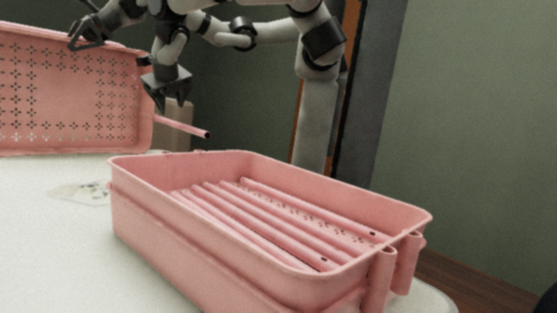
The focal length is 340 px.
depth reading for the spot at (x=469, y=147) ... 216 centimetres
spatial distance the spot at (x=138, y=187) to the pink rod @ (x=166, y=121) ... 52 centimetres
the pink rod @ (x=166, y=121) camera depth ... 93 centimetres
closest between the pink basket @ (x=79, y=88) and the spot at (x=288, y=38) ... The pink basket @ (x=79, y=88)
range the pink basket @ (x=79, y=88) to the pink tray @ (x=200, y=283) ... 78 centimetres
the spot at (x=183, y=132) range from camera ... 234 centimetres
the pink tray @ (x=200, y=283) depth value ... 36 centimetres
